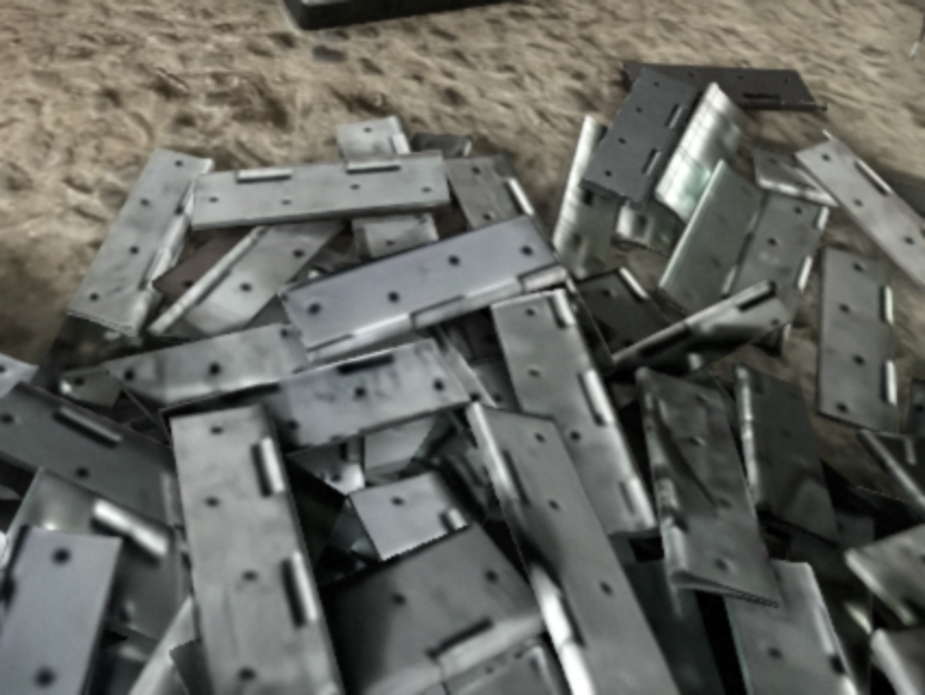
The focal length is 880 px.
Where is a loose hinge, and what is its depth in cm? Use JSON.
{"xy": [910, 235], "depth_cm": 49.4}
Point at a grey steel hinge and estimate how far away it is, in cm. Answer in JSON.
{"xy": [609, 172], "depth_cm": 49.0}
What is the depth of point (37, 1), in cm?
54.7
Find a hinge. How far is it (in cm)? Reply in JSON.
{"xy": [263, 585], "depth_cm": 26.8}
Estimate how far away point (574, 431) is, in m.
0.345
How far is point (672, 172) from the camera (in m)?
0.496
